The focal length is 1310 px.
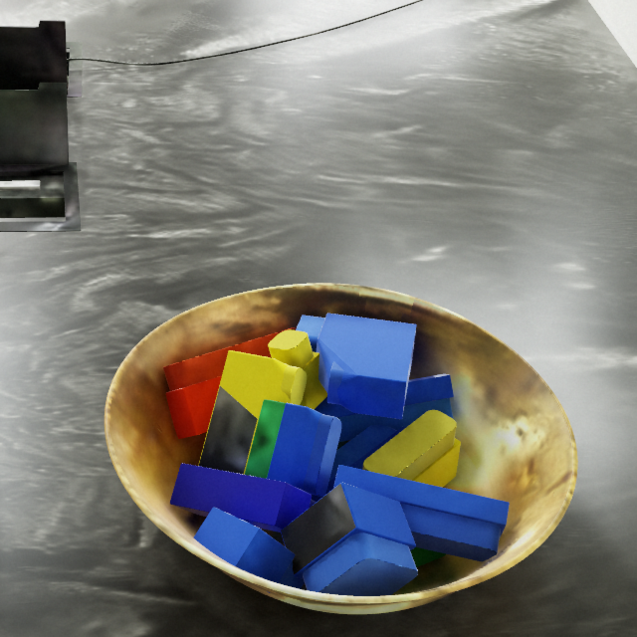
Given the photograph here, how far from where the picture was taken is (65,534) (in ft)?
3.242

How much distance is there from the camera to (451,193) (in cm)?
141.8

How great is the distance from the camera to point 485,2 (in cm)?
181.6

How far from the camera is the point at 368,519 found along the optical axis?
89.3 cm

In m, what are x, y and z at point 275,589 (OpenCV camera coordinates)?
(-0.028, 0.176, 0.849)

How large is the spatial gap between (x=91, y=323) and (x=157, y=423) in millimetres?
202

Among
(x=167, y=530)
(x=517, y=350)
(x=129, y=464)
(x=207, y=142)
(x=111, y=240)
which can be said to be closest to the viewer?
(x=167, y=530)

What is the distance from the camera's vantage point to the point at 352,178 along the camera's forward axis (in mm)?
1425

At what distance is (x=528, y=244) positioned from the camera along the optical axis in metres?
1.353

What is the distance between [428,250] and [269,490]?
0.465m

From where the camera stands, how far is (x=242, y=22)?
170.2 centimetres

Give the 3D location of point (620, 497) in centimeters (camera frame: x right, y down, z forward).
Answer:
(24.8, 14.7, 107.2)

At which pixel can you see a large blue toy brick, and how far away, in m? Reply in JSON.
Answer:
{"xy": [383, 355], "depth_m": 1.029}

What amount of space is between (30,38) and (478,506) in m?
0.815

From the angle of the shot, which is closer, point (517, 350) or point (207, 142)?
point (517, 350)

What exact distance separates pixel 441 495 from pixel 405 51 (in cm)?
86.5

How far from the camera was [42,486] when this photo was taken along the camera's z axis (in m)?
1.025

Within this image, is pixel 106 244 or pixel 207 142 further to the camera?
pixel 207 142
